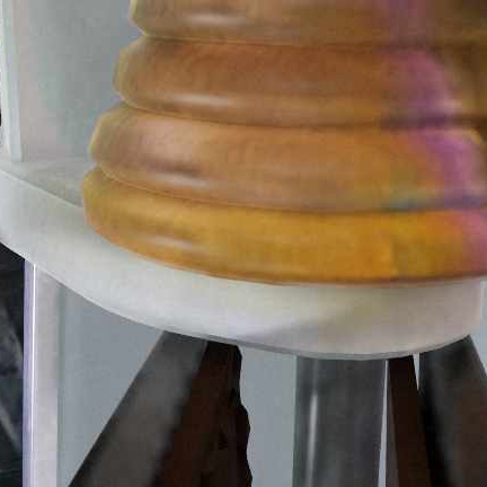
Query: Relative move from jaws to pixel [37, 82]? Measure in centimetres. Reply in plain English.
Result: The gripper-frame move from the fingertips to pixel [37, 82] is 2.8 cm to the left, 3.0 cm up and 2.0 cm forward.
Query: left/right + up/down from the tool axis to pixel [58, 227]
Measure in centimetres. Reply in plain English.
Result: Pointing the fingers straight at pixel [58, 227] calls for a shift of 2.3 cm to the left and 2.0 cm up.
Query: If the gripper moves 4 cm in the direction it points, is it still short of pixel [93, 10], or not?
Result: no
